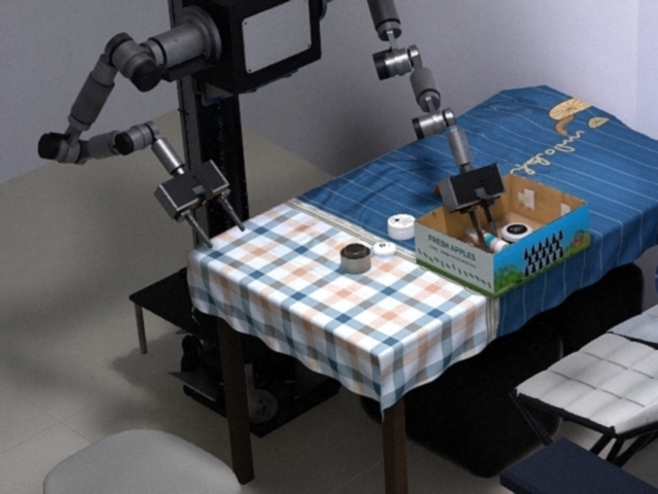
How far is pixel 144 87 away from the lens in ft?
14.138

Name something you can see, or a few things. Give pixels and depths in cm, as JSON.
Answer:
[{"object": "metallic cylinder", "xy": [353, 267], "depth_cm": 432.8}, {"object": "chair", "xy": [625, 390], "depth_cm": 422.1}]

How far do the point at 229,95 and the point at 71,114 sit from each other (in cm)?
42.4

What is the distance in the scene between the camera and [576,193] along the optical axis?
4.624 m

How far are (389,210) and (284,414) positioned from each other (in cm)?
68.9

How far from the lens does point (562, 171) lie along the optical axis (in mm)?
4738

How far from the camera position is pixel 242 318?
442.1 cm

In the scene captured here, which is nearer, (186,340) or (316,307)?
(316,307)

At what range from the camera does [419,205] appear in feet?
15.170

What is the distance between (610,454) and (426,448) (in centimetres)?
49.2

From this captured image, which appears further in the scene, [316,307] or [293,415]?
[293,415]

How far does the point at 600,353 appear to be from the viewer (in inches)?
172.95

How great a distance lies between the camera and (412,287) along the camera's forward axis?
426.9 centimetres

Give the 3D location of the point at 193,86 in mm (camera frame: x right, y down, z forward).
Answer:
(-348, -411, 4717)

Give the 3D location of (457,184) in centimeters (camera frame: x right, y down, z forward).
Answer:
(30.1, -14.6, 431.5)

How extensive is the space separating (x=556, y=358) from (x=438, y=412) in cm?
33.4

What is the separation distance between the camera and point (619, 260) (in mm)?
4544

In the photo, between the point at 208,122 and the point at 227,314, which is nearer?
the point at 227,314
